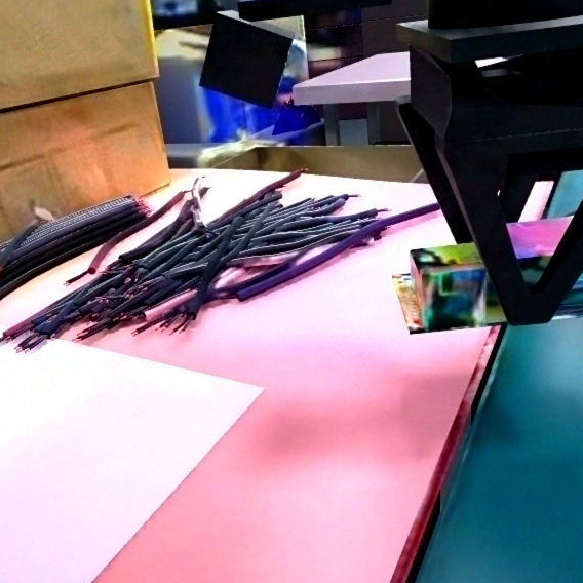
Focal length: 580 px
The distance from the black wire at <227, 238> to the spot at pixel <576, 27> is 12.7 inches.
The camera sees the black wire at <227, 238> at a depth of 17.5 inches.
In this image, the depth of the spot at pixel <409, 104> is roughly 9.1 inches.
